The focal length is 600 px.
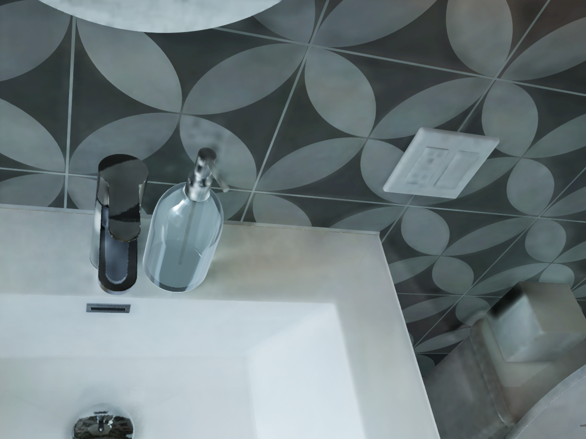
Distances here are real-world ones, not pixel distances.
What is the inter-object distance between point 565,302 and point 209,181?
2.422 ft

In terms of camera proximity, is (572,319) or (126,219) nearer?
(126,219)

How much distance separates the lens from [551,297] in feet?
3.459

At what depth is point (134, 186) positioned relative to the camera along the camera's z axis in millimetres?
595

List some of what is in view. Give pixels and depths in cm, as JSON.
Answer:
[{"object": "clear soap dispenser", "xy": [176, 212], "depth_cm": 62.4}]

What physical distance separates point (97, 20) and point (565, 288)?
0.910m

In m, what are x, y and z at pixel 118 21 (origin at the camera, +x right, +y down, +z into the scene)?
(-0.154, -0.175, 0.533)

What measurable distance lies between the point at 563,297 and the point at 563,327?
0.069 m

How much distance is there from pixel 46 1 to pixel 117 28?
0.200ft

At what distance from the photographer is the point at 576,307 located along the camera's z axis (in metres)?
1.056

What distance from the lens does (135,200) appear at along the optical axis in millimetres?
583

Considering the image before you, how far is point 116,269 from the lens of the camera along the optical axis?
22.92 inches

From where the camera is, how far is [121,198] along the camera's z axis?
579 millimetres

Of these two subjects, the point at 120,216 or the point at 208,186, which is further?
the point at 208,186

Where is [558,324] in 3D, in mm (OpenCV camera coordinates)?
(448, 178, 1017)

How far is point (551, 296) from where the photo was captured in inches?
41.58

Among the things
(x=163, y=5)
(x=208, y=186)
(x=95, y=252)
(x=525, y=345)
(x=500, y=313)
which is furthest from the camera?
(x=500, y=313)

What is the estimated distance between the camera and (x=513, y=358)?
106.5cm
